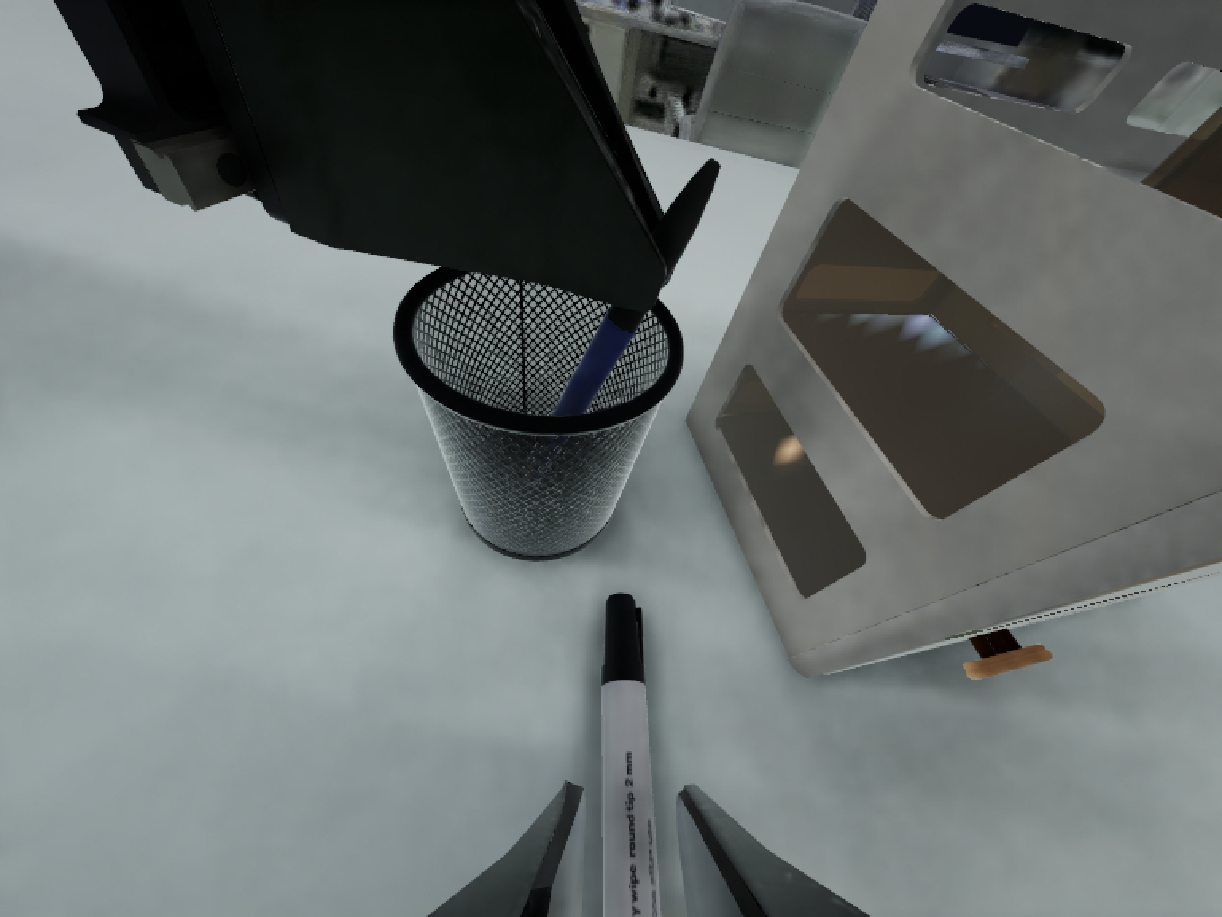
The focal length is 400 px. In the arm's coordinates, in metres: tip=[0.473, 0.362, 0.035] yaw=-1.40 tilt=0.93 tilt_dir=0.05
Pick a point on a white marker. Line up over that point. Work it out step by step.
White marker: pixel (627, 696)
Spot straight below the gripper: (596, 776)
Offset right in the image ≈ 0.007 m
Offset up in the image ≈ 0.021 m
Image right, in the arm's axes = (cos(yaw), sin(yaw)) = (cos(-1.40), sin(-1.40)) = (0.170, -0.985)
Image up, in the arm's axes = (-sin(yaw), cos(yaw)) = (0.985, 0.170)
Move = offset right · image right + offset up · image up = 0.007 · (0.170, -0.985) + 0.021 · (0.985, 0.170) = (0.022, -0.003) m
New position = tip + move = (0.473, 0.362) + (0.022, -0.003) = (0.495, 0.359) m
Length of the move = √(0.022² + (-0.003)²) = 0.022 m
Lined up to begin with (within 0.02 m)? 0.022 ≥ 0.02, so no
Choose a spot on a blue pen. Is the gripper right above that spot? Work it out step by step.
Blue pen: pixel (594, 368)
Spot straight below the gripper: (596, 776)
Offset right in the image ≈ -0.016 m
Offset up in the image ≈ 0.102 m
Image right, in the arm's axes = (cos(yaw), sin(yaw)) = (cos(-1.40), sin(-1.40)) = (0.170, -0.985)
Image up, in the arm's axes = (-sin(yaw), cos(yaw)) = (0.985, 0.170)
Move = offset right · image right + offset up · image up = -0.016 · (0.170, -0.985) + 0.102 · (0.985, 0.170) = (0.098, 0.033) m
New position = tip + move = (0.473, 0.362) + (0.098, 0.033) = (0.571, 0.395) m
Length of the move = √(0.098² + 0.033²) = 0.103 m
Lined up (within 0.02 m)? 0.103 ≥ 0.02, so no
